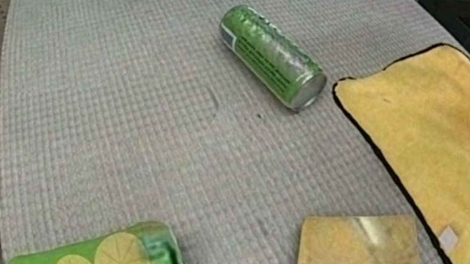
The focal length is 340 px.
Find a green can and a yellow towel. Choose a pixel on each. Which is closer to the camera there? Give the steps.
Green can: at (255, 38), depth: about 37.2 cm
Yellow towel: at (457, 161), depth: about 32.0 cm
Comparison: 32.0 < 37.2
Closer: yellow towel
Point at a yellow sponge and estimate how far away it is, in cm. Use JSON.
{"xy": [326, 259], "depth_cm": 23.8}
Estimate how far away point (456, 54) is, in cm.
44.6
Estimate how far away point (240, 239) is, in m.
0.275
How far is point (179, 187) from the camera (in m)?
0.307
